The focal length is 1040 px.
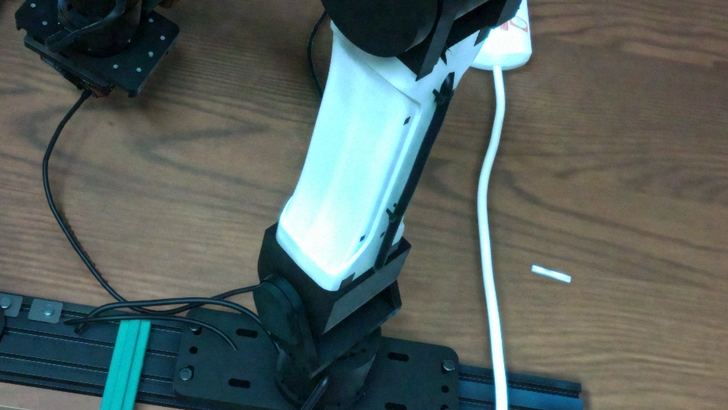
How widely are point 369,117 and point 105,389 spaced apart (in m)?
0.30

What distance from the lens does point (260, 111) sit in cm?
90.0

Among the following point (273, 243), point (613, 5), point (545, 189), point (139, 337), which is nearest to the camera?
point (273, 243)

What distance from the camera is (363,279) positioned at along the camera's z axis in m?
0.61

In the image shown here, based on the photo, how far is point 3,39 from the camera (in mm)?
891

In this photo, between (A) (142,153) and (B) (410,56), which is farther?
(A) (142,153)

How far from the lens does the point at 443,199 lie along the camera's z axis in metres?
0.88

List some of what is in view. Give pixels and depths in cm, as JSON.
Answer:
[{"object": "white power cord", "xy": [499, 120], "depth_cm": 93.9}, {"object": "black cable", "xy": [59, 127], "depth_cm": 79.5}]

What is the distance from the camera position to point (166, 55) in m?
0.92

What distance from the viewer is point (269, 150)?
87.5 centimetres

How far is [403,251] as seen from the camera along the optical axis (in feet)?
2.08

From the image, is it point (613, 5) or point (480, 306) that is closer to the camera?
point (480, 306)

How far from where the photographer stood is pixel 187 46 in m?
0.93

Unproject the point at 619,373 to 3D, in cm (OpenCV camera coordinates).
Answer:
(19.9, 13.1, 81.2)

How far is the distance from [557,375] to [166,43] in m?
0.39

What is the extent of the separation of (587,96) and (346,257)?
19.06 inches

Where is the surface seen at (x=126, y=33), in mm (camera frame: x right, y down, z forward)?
(-166, -120, 720)

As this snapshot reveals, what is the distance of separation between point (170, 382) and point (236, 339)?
54mm
